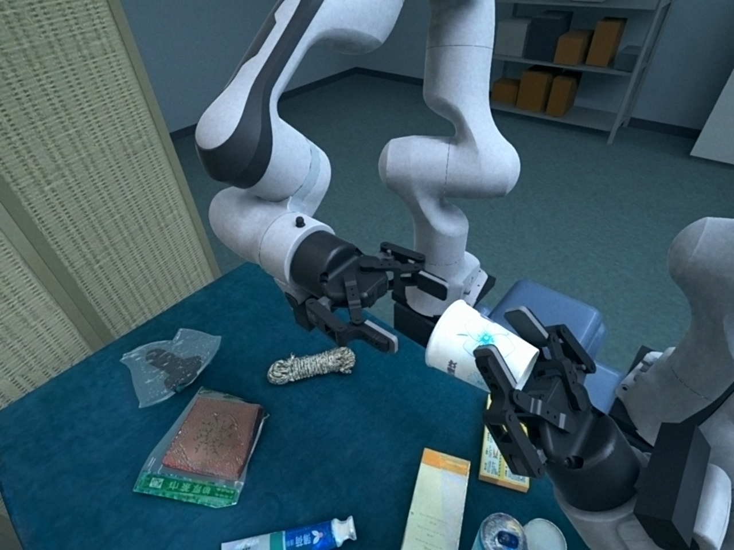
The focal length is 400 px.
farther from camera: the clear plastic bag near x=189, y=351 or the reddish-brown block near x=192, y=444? Between the clear plastic bag near x=189, y=351 and the reddish-brown block near x=192, y=444, the more distant from the lens is the clear plastic bag.
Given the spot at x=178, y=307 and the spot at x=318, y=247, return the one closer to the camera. Depth-wise, of the spot at x=178, y=307 and the spot at x=318, y=247, the nearer is the spot at x=318, y=247.
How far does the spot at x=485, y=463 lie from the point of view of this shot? The depth of the spot at x=485, y=463 is 66.7 cm.
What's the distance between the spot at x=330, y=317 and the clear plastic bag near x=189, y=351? The estimated distance from the clear plastic bag near x=189, y=351 to the spot at x=330, y=317 is 59.0 cm.
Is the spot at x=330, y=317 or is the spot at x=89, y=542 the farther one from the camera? Depth comparison of the spot at x=330, y=317 and the spot at x=89, y=542: the farther is the spot at x=89, y=542.
